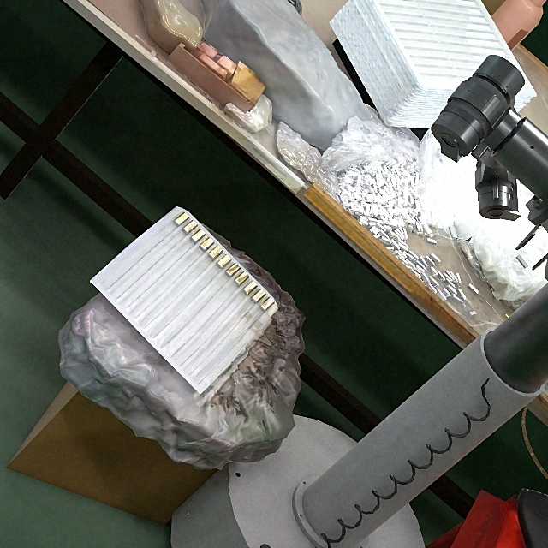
Q: Not the pixel distance, the real one: how far is the white tray near (155, 298) from the spot at (303, 192)? Roughly is fine.
A: Close to 0.4 meters.
Q: Estimate the camera's range to the white tray near (155, 298). Roughly is fine.
A: About 3.8 meters.
Q: Quick one: the spot at (207, 443) nearer the lens than the spot at (238, 192)?
A: yes
Q: How far away does the spot at (280, 204) sit from the point where this was shot? Roughly is fine.
A: It's about 5.1 meters away.
Q: What's the camera's distance to the spot at (309, 499)? Roughly is fine.
A: Roughly 4.0 meters from the viewpoint.
